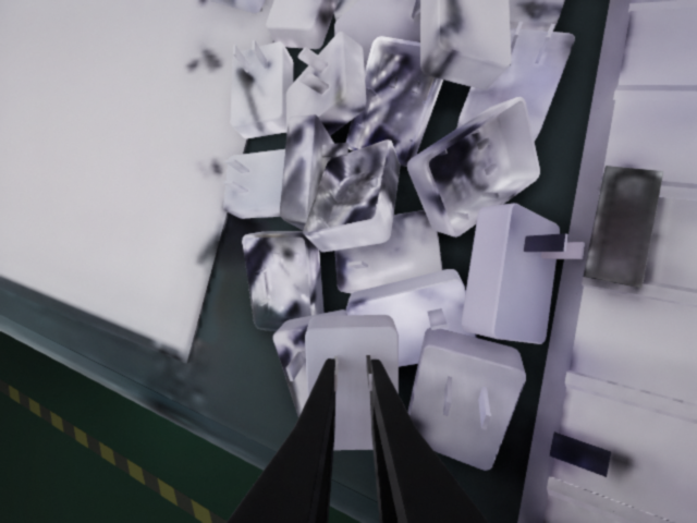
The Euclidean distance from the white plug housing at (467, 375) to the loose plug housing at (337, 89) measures fourteen centimetres.
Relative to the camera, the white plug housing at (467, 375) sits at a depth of eleven centimetres.
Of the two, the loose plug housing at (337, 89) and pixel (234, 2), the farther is pixel (234, 2).
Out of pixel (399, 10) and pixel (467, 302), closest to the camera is pixel (467, 302).
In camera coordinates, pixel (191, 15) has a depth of twenty-two centimetres.
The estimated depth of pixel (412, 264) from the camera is fourteen centimetres.
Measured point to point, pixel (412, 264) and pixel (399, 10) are fourteen centimetres apart.
